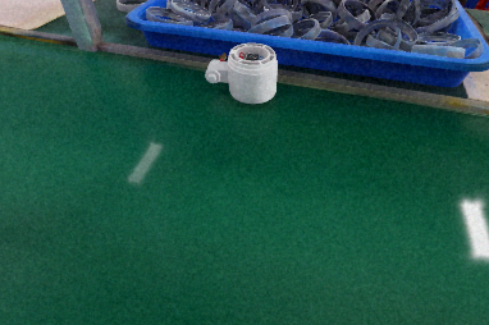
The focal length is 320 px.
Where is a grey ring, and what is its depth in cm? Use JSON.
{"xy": [197, 9], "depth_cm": 50.2}
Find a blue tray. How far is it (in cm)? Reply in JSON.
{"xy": [330, 56], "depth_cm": 40.1}
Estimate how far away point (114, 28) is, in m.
0.500
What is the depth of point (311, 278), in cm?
22.7
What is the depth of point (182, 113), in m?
0.360
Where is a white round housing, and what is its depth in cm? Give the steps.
Pixel: (251, 77)
Endpoints: (206, 73), (276, 73)
Span in pixels = 276 - 206 = 70 px
True span ≈ 8.0 cm
Depth = focal length × true span / span in pixels = 320 × 8.0 / 70 = 36.6 cm
